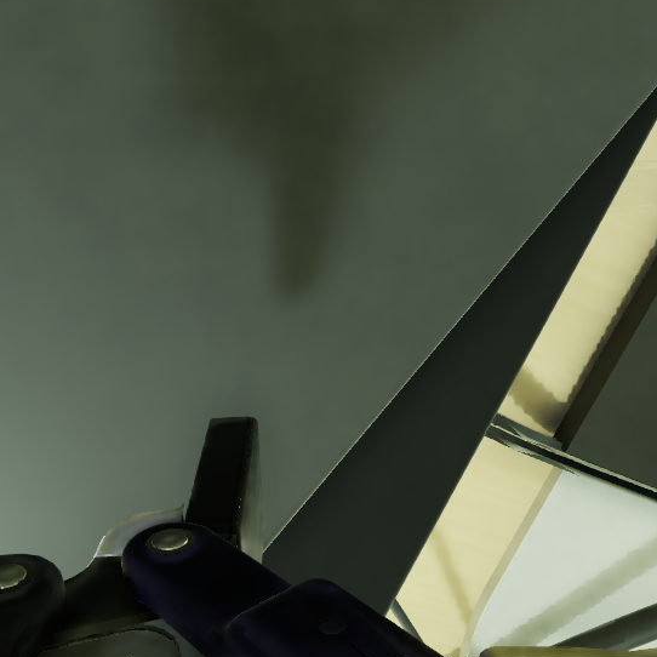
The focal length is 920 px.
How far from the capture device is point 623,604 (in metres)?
0.381

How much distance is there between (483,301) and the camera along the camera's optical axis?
22.3 cm

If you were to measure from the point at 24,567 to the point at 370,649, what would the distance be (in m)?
0.045

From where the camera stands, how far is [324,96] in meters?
0.175

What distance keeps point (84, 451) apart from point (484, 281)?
0.090 m

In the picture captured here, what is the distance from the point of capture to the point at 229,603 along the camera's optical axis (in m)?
0.097

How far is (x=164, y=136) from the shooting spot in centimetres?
16.9

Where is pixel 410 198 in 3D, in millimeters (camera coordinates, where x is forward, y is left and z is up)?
(186, -16, 26)

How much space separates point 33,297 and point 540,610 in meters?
0.271

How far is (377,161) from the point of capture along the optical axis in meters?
0.181

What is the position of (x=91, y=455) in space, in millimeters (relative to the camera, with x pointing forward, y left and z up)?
(184, 48, -26)

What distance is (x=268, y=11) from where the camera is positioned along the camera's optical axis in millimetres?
167

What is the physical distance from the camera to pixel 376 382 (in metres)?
0.196

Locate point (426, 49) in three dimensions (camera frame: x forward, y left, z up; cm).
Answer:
(17.7, -1.8, 5.2)

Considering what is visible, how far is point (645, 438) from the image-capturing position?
342mm
